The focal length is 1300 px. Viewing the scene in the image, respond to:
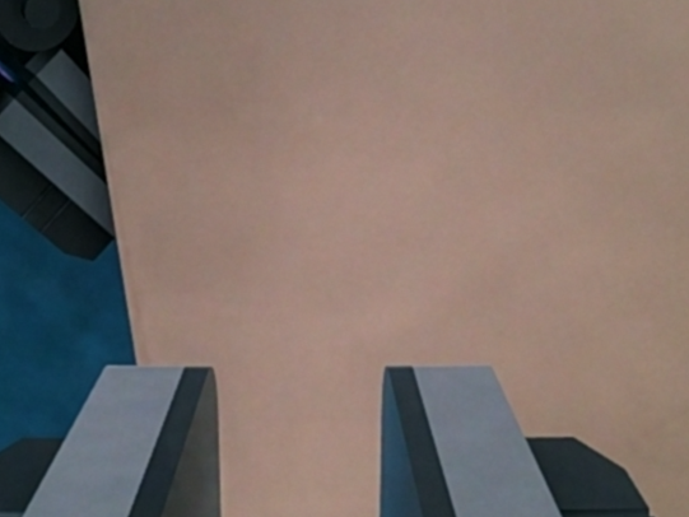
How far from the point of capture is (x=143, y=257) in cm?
19.4

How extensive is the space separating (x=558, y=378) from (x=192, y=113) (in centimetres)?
7.4

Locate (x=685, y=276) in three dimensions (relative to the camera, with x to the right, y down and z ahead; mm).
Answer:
(53, 3, 204)

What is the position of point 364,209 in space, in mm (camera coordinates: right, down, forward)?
(3, -7, 194)

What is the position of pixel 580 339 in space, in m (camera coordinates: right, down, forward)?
(0.038, 0.013, 0.208)

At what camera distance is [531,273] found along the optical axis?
20.1cm

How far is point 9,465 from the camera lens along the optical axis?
0.08 metres

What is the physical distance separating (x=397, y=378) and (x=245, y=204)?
11.4cm

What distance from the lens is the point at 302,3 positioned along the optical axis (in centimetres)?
17.8

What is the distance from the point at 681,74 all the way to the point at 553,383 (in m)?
0.05

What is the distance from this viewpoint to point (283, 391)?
20.7cm

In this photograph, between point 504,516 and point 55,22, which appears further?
point 55,22

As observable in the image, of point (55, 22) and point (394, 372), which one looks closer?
point (394, 372)

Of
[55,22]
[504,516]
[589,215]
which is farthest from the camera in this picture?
[589,215]

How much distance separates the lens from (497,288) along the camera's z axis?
7.95 inches

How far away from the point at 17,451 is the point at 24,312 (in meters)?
0.21

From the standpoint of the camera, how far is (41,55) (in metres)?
0.18

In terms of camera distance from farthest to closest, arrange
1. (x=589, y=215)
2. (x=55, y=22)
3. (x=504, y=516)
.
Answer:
1. (x=589, y=215)
2. (x=55, y=22)
3. (x=504, y=516)

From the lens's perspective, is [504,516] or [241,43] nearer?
[504,516]

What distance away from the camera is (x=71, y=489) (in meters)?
0.06

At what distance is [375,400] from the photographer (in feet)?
0.69

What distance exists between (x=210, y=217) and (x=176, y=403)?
0.386ft

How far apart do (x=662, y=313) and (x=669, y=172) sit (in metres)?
0.02
